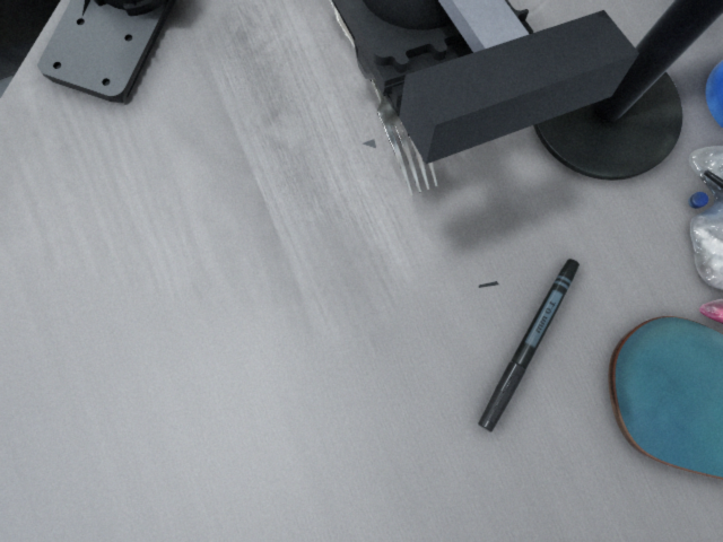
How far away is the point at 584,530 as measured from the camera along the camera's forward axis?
0.377m

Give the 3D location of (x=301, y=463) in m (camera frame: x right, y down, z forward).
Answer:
(-0.041, 0.130, 0.382)

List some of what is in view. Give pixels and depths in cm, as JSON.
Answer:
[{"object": "silver fork", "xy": [386, 116], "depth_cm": 36.4}, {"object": "black marker", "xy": [526, 346], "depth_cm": 39.2}]

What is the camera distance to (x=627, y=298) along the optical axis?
0.413 meters

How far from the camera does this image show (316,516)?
1.229ft

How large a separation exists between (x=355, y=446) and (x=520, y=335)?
140 mm

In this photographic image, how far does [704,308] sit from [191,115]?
40.7 centimetres

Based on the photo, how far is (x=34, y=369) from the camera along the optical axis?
391mm

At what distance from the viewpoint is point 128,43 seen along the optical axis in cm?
43.3

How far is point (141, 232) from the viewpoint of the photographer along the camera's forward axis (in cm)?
41.5

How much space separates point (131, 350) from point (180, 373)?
3.8 cm

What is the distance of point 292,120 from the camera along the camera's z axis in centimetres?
43.8

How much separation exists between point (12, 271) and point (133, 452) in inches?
6.18

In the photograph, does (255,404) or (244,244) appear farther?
(244,244)

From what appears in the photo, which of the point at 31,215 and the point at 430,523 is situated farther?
the point at 31,215

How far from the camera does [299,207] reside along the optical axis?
42.2 centimetres

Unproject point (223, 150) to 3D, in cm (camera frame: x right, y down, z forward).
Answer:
(-10.5, -9.1, 43.1)
